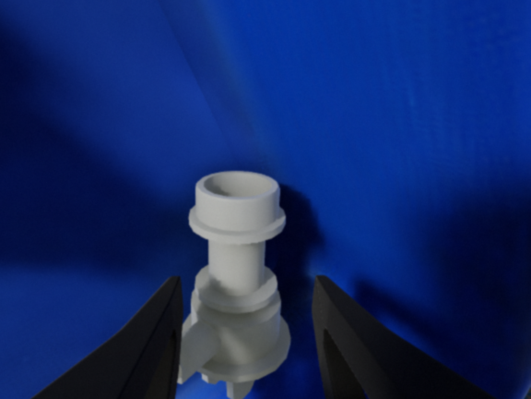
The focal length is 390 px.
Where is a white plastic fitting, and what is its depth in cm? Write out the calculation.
Location: (247, 297)
Opposite edges: (231, 398), (247, 171)
Span in pixels = √((247 − 231)² + (398 − 171)²) = 228 px
True span ≈ 7.9 cm
Distance = focal length × true span ÷ span in pixels = 390 × 7.9 ÷ 228 = 13.5 cm
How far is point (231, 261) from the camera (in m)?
0.12
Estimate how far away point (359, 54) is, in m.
0.08
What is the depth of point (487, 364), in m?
0.12
